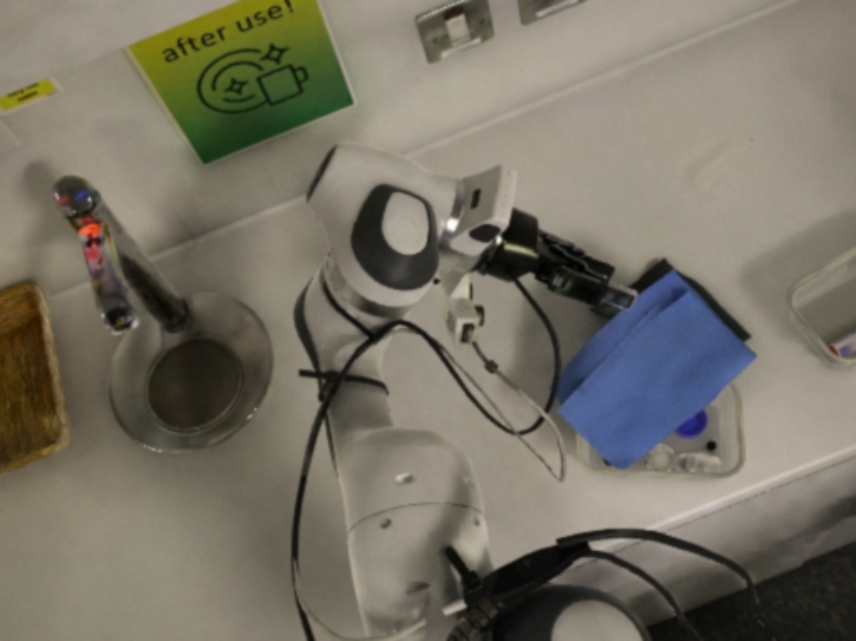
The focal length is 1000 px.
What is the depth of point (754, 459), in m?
1.091
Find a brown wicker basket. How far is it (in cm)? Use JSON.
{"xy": [22, 392], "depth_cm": 130.2}
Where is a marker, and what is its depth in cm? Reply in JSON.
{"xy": [841, 347], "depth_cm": 110.7}
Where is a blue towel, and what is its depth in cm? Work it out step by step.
Pixel: (677, 370)
Endpoints: (581, 436), (713, 311)
Size in the image = √((713 - 581)² + (436 - 311)²) = 182 px
Actual size ≈ 19.6 cm
Distance = focal length · actual size / size in the image = 1000 · 19.6 / 182 = 107.7 cm
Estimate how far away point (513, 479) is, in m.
1.132
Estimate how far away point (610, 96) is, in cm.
134.2
